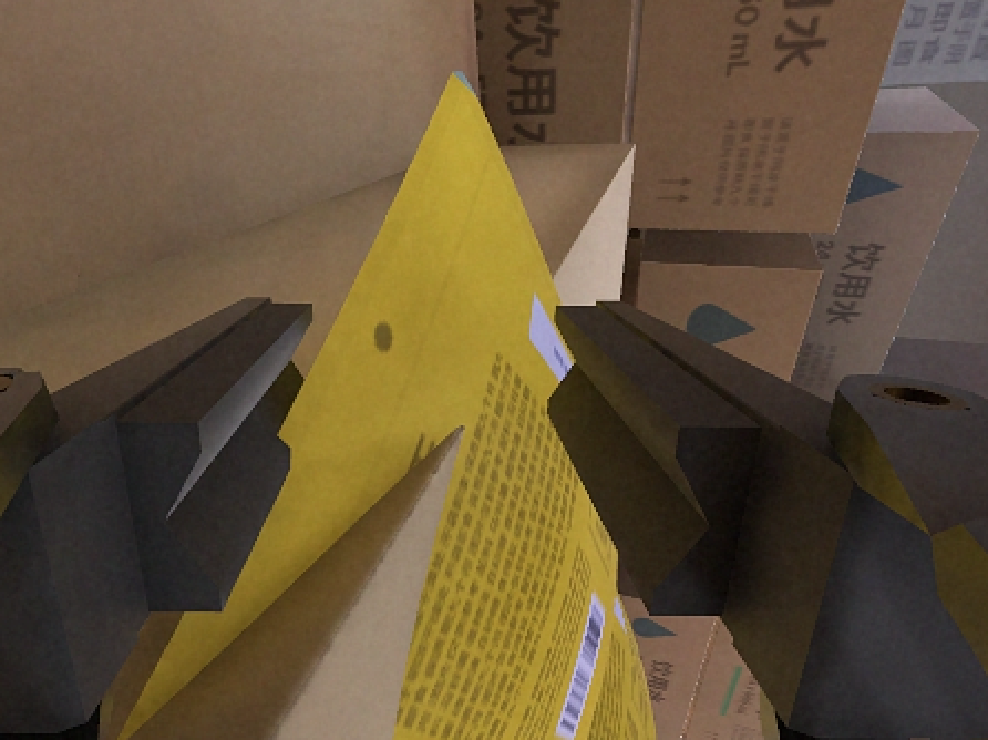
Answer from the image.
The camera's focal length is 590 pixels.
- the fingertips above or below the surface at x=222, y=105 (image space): Below.
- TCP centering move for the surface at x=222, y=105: 4 inches left and 3 inches up.
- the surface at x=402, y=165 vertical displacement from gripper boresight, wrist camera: 2 inches up.
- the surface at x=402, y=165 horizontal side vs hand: Left.
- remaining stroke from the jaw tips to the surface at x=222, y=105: 9 inches.
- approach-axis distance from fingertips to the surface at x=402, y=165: 17 inches.
